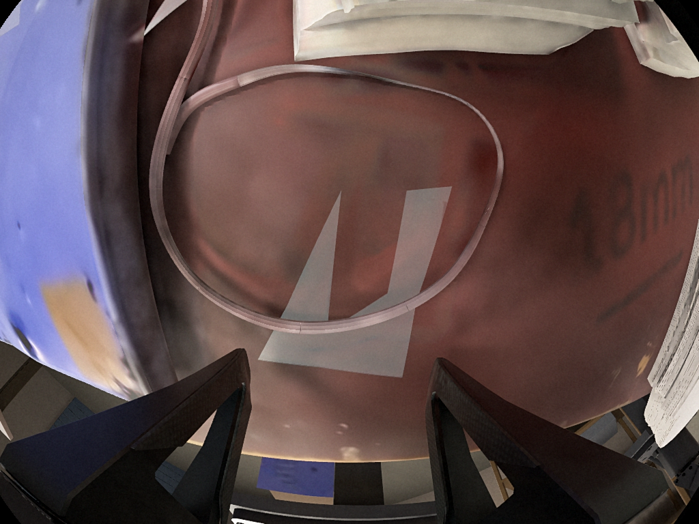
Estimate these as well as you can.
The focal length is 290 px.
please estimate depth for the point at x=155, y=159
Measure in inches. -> 2.9 inches or so.
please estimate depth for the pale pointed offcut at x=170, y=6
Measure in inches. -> 2.3 inches or so.
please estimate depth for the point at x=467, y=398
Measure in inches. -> 2.5 inches or so.
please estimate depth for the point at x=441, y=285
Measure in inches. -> 3.6 inches or so.
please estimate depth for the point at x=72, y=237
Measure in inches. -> 2.5 inches or so.
